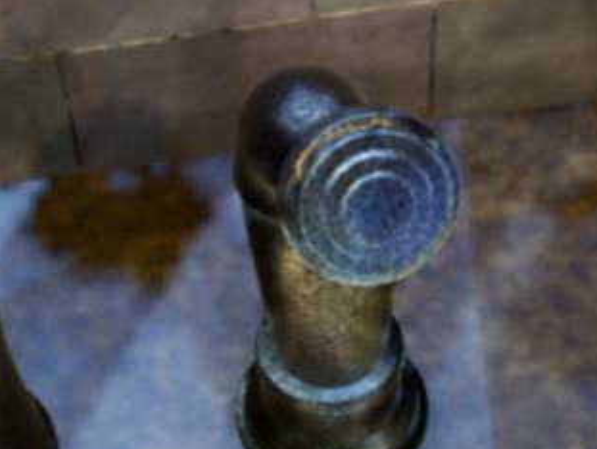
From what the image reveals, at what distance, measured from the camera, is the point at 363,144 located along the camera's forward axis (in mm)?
318

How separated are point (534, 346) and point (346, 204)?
5.78 inches

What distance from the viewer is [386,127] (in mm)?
319

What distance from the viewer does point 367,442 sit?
1.383ft

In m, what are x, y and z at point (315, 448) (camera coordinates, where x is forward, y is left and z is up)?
(0.421, -0.004, -0.053)

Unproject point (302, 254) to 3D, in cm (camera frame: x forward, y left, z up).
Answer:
(32.5, -0.1, -0.5)

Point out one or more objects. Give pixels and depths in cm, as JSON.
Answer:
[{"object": "side sprayer", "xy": [338, 189], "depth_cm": 31.8}]

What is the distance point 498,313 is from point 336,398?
6.9 centimetres

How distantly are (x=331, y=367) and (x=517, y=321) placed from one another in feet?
0.252

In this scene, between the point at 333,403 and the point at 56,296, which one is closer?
the point at 333,403

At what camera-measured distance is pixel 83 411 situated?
444 mm

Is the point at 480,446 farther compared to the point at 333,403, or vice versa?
the point at 480,446

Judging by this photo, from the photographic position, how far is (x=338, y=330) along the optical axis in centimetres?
38.6

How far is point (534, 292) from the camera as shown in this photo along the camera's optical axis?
46.2 cm

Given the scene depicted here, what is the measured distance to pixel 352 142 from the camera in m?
0.317

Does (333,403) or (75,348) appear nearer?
(333,403)

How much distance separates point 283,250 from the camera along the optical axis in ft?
1.223

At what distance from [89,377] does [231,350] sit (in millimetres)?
37
